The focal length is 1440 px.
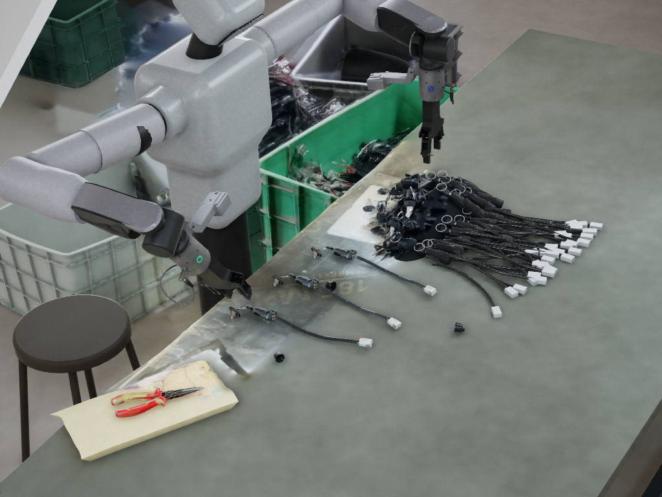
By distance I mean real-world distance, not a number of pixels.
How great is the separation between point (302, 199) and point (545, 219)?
2.612 feet

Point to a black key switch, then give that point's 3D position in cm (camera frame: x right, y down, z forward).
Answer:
(264,314), at (-13.3, 13.2, 289.4)

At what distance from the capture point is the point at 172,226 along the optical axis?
2.52m

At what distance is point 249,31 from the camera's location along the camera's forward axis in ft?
10.22

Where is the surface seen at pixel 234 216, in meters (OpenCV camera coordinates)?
(-0.210, -0.069, 3.126)

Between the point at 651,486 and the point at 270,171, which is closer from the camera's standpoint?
the point at 651,486

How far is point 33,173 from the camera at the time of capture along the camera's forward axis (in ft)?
8.62

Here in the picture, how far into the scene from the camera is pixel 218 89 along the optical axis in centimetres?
291.6

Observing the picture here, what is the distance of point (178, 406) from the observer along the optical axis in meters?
2.66

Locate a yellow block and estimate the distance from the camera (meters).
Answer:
(112, 432), 2.606 meters

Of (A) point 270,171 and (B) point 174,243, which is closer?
(B) point 174,243

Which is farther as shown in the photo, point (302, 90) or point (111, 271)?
point (302, 90)

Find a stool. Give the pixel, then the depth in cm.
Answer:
(75, 326), 364.2 cm

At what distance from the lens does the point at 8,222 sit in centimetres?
443.3

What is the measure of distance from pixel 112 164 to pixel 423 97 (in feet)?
2.57

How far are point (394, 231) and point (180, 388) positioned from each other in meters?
0.68

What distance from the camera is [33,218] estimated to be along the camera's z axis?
4.50 m

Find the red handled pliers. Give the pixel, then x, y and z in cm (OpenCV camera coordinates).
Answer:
(157, 394), at (-32.2, 27.1, 267.3)

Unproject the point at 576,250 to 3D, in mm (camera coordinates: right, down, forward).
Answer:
(520, 5, 3043)

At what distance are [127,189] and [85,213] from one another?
2.21m

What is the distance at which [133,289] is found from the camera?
4337 millimetres
